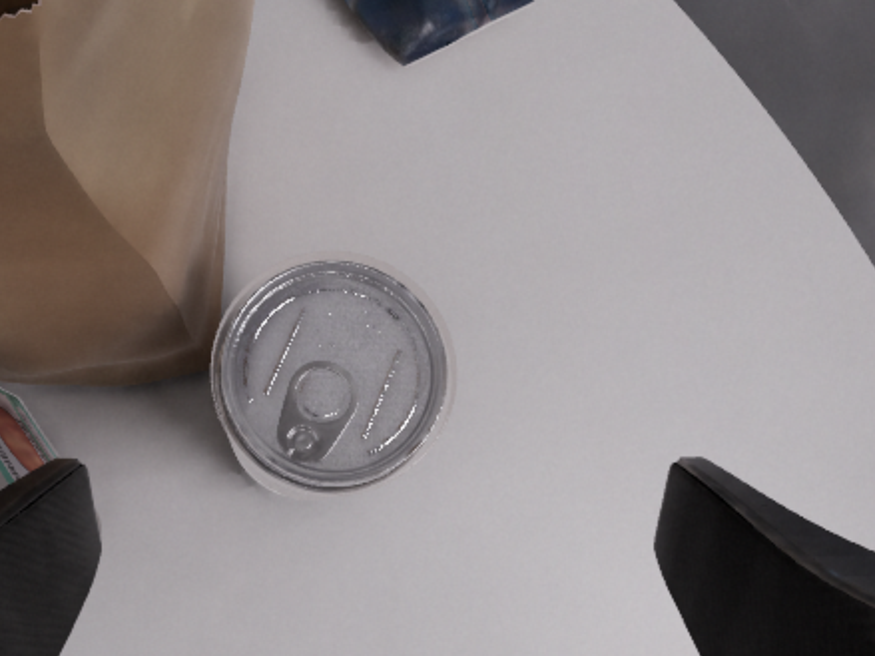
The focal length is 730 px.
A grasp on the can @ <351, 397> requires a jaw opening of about 7 cm.
